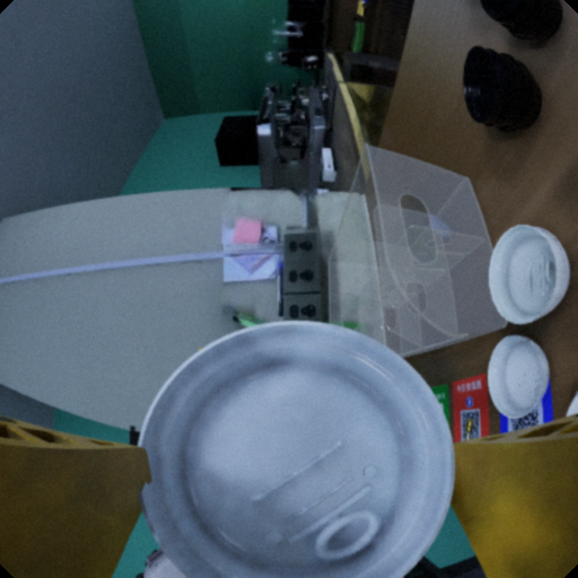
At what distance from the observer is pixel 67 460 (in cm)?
3.0

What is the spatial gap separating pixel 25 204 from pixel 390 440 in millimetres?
1863

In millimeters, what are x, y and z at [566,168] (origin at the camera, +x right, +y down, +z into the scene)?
(241, -104, 134)

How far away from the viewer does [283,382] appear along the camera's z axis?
0.08 metres

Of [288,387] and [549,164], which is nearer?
[288,387]

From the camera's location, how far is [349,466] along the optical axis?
2.66 inches

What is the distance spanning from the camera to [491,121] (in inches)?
6.92

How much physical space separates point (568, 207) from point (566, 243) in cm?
3.2

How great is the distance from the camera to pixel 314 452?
7.1 centimetres

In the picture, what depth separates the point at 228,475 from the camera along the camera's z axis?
6.7 cm

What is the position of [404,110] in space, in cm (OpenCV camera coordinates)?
(24.9, -38.5, 46.9)

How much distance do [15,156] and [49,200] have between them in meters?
0.40

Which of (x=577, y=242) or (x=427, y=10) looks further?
(x=427, y=10)

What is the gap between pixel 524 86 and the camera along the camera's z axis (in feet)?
0.42

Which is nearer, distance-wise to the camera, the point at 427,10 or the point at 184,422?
the point at 184,422

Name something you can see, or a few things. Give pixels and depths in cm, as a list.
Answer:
- clear divided organizer [413, 277]: 23.3 cm
- grey socket box [298, 290]: 63.8 cm
- white lid [247, 427]: 7.5 cm
- black lid [513, 103]: 14.4 cm

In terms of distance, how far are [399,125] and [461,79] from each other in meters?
0.26

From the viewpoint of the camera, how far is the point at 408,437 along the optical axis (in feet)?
0.23
